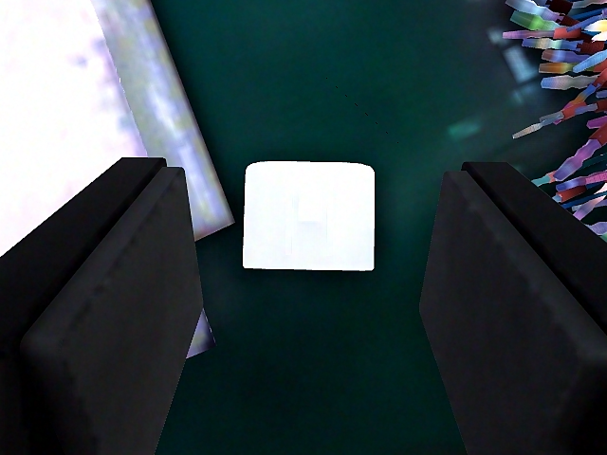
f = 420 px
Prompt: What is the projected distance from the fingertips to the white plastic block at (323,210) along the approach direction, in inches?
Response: Only counting the approach direction, the white plastic block at (323,210) is forward of the fingertip plane by 0.8 in.

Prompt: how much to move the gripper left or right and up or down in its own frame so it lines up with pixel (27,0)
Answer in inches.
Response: To center pixel (27,0) on the tool axis, the gripper moves 2.5 in to the left and 1.3 in up.

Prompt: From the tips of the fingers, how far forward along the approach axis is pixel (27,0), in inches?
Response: The axial distance from the jaws to pixel (27,0) is 1.8 in.

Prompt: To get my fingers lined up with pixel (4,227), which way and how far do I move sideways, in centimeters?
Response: Centering the tool tip on pixel (4,227) calls for a sideways translation of 6.5 cm to the left.

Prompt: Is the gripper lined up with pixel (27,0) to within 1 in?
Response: No.

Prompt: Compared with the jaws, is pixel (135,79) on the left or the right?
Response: Pixel (135,79) lies to the gripper's left.

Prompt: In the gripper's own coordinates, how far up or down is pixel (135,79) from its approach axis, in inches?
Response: The TCP, moving up or down in the tool frame to center on pixel (135,79), needs to go 0.7 in up.

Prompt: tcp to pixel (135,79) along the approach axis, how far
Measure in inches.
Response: Along the gripper's pointing direction, pixel (135,79) lies ahead of the fingertips by 1.8 in.

